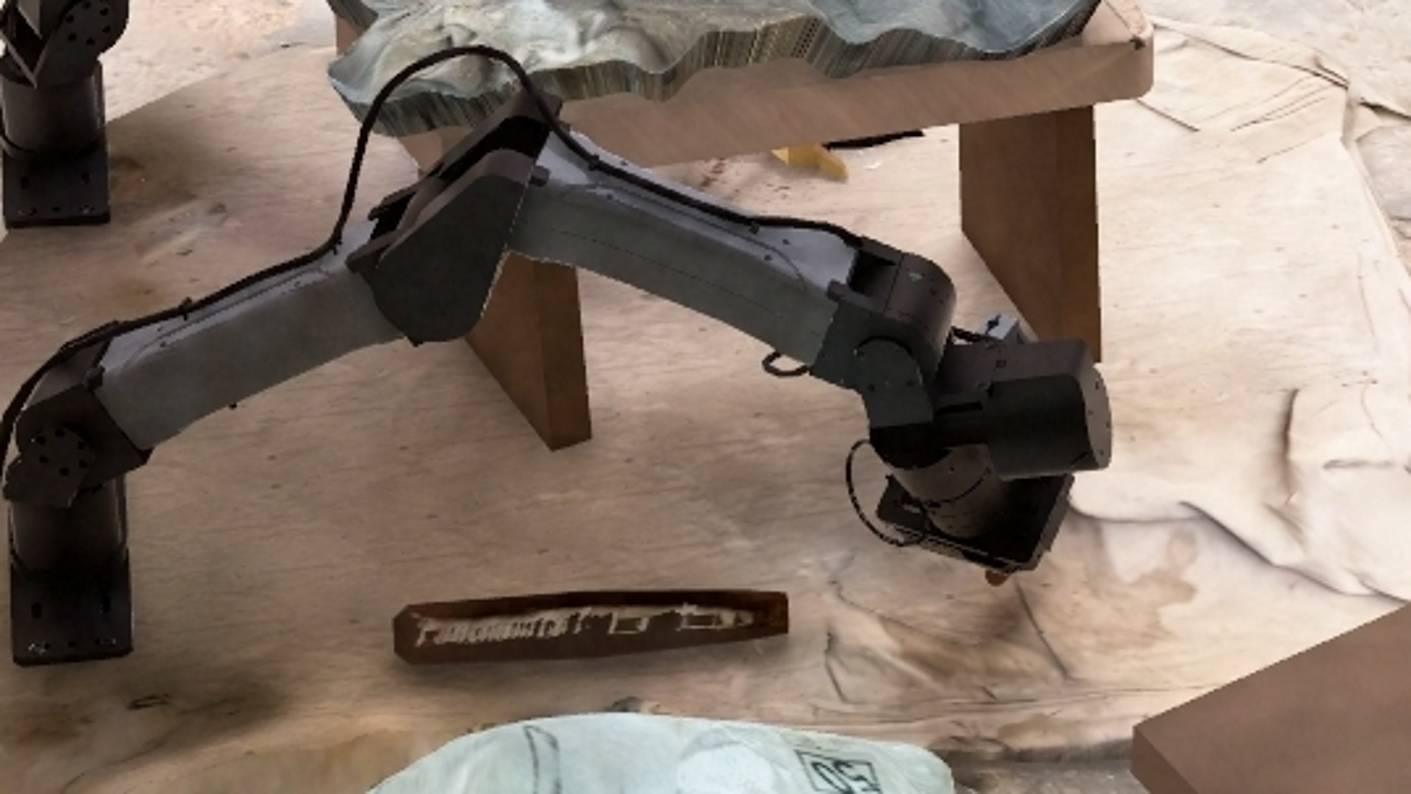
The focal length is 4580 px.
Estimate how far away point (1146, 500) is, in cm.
276.1
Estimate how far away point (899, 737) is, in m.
2.606
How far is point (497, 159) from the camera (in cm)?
245.3
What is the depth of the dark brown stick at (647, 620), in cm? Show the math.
Actual size ≈ 22.7 cm
Edges: (394, 636), (788, 612)
Size in pixels = sqrt((788 - 394)^2 + (636 - 612)^2) = 395 px
Distance = focal length * actual size / size in pixels = 4580 * 22.7 / 395 = 263.2 cm
